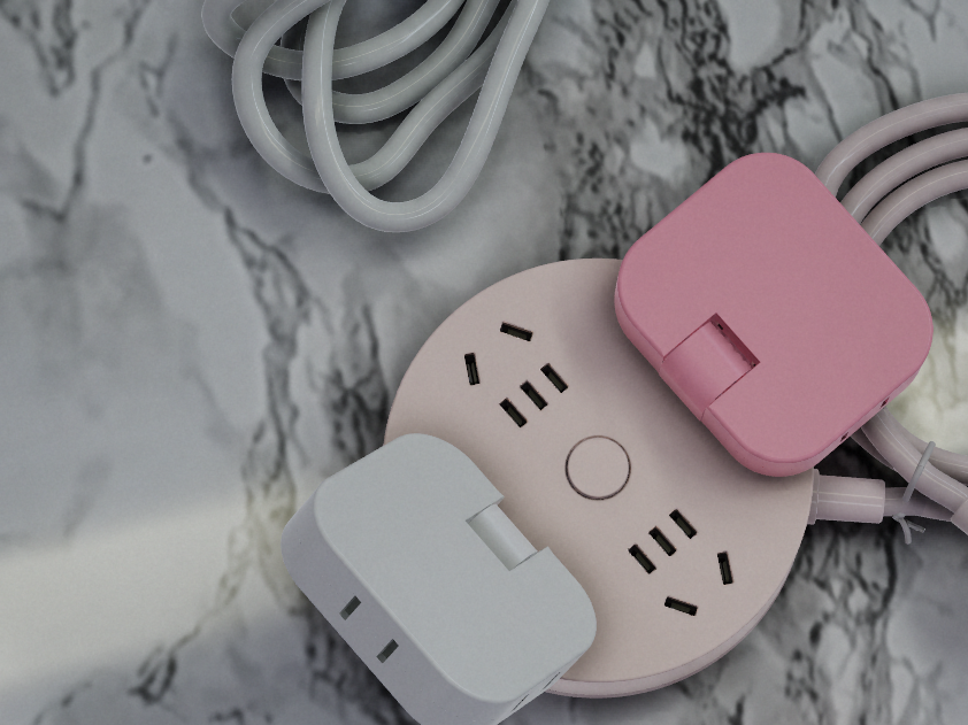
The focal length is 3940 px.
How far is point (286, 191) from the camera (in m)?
0.96
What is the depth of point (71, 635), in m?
0.94
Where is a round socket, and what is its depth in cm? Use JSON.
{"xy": [527, 413], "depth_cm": 92.1}
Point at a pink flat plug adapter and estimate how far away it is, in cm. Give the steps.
Position in the image: (746, 252)
Opposite edges: (677, 206), (867, 421)
Span in the image = √((867 - 677)² + (421 - 206)²) = 287 px
Physical span ≈ 6.7 cm
Distance from the camera = focal length × physical span / span in the image = 3940 × 6.7 / 287 = 92.0 cm
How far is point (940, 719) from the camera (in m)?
0.94
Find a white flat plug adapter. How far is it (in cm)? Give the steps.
Position in the image: (366, 549)
Opposite edges: (340, 471), (536, 697)
Span in the image = √((536 - 340)² + (697 - 471)²) = 299 px
Physical span ≈ 6.7 cm
Distance from the camera = focal length × physical span / span in the image = 3940 × 6.7 / 299 = 88.3 cm
